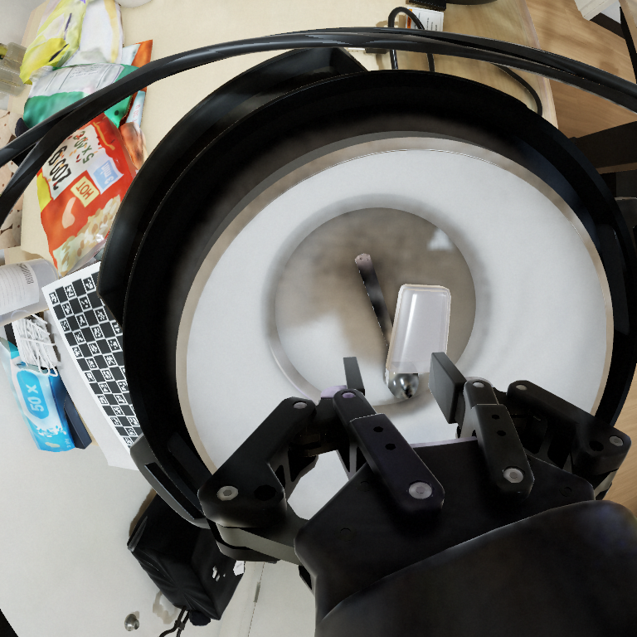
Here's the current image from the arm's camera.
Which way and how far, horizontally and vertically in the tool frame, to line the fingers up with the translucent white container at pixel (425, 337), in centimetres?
Right: 4.7 centimetres and down: 1.3 centimetres
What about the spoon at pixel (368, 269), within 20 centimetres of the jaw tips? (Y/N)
Y
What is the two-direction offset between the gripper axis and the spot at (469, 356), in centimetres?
Right: 10.1 centimetres and down: 3.9 centimetres
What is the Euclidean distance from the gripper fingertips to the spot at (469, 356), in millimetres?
155 millimetres
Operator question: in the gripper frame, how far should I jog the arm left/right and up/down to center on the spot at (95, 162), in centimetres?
Left: 29.1 centimetres and up: 16.6 centimetres
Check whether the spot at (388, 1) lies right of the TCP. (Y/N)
Y
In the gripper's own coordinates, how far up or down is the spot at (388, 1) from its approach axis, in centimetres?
Up: 38.1 centimetres
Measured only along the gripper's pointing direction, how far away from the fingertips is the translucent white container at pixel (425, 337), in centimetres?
9.4 centimetres
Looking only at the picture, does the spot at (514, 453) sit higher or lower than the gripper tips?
Lower
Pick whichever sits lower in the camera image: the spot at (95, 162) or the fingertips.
The fingertips
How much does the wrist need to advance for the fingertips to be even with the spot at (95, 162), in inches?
5.5 inches
